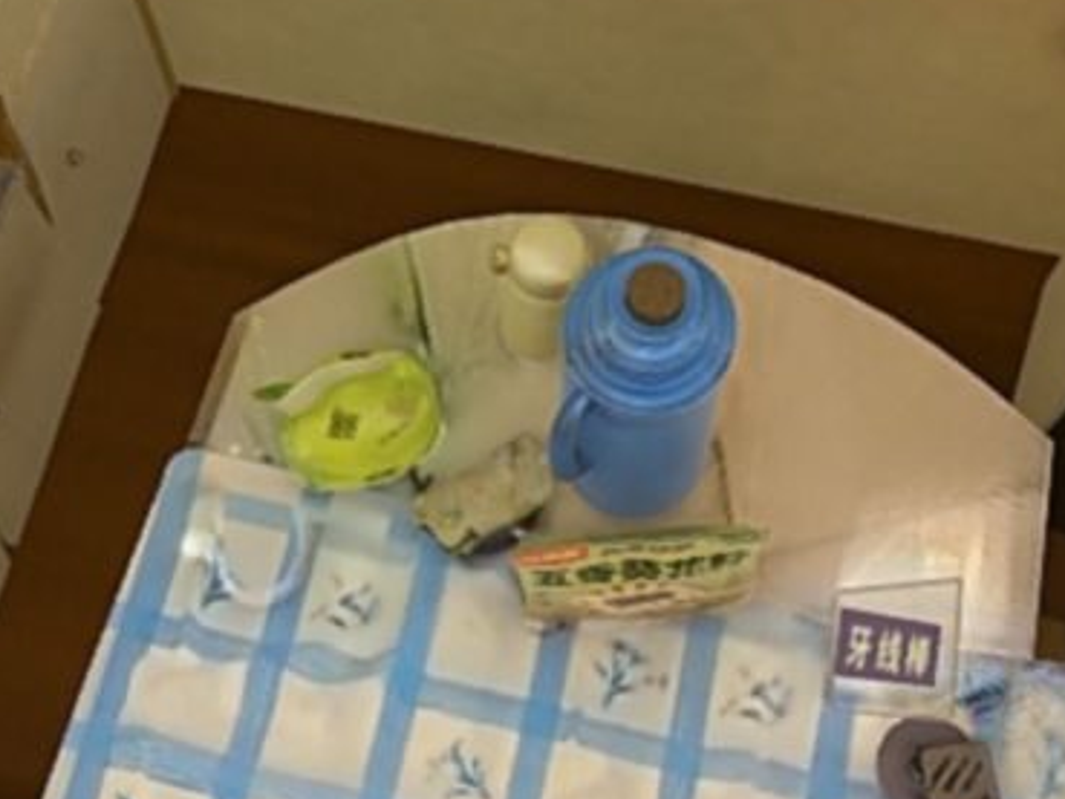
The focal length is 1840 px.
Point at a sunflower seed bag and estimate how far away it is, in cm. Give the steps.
Location: (630, 581)
Opposite edges: (523, 582), (752, 565)
Size in the image = sqrt((752 - 523)^2 + (582 - 565)^2) = 230 px
Actual size: about 18.0 cm
Depth = focal length * actual size / size in the image = 1840 * 18.0 / 230 = 144.0 cm
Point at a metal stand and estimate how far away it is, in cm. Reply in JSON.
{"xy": [956, 780], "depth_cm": 141.9}
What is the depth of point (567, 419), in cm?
136.0
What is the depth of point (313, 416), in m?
1.56
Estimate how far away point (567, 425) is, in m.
1.36
